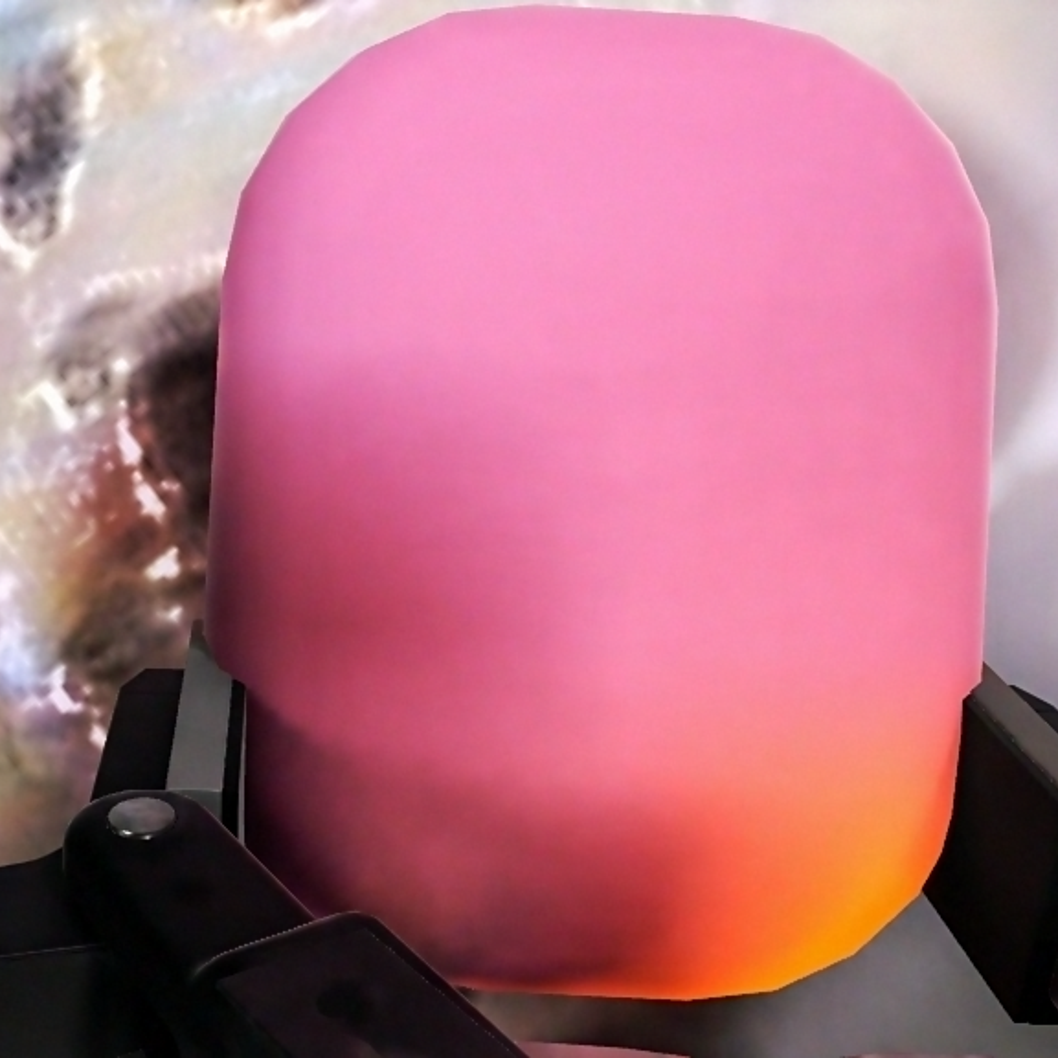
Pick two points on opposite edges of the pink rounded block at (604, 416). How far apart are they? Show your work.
Actual size ≈ 9.5 cm
Edge pixels: (574, 995), (626, 9)
Apparent size = √((626 − 574)² + (995 − 9)²) = 987 px
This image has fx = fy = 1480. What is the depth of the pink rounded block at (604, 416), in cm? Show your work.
Distance from the camera = focal length × actual size / apparent size = 1480 × 9.5 / 987 = 14.2 cm
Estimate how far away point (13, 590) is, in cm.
19.3
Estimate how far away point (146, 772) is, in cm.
13.3
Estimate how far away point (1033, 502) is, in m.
0.179
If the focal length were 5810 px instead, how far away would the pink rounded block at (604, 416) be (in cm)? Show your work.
Distance from the camera = focal length × actual size / apparent size = 5810 × 9.5 / 987 = 55.9 cm
